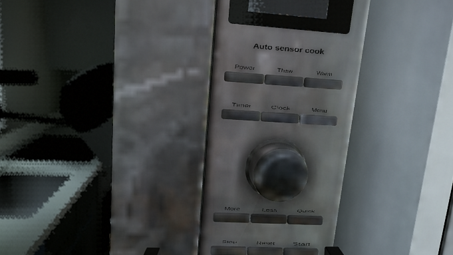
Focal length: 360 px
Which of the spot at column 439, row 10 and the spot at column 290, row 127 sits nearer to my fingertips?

The spot at column 290, row 127

